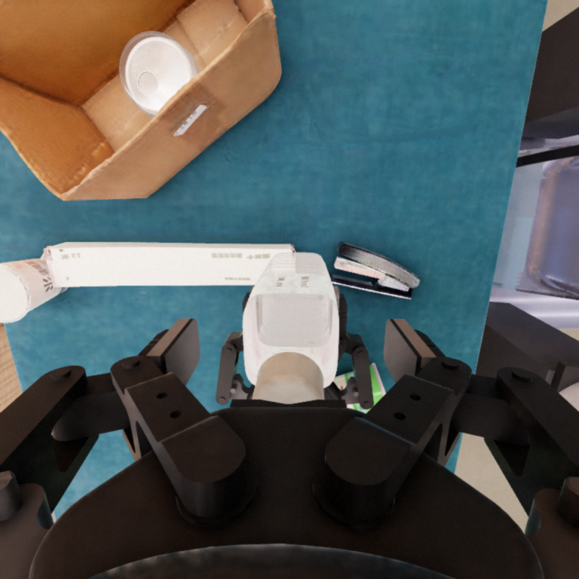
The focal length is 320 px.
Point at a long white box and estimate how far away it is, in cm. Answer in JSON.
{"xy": [107, 264], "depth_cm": 40.2}
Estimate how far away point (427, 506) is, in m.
0.058
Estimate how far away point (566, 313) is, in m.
0.772
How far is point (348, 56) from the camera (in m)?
0.363
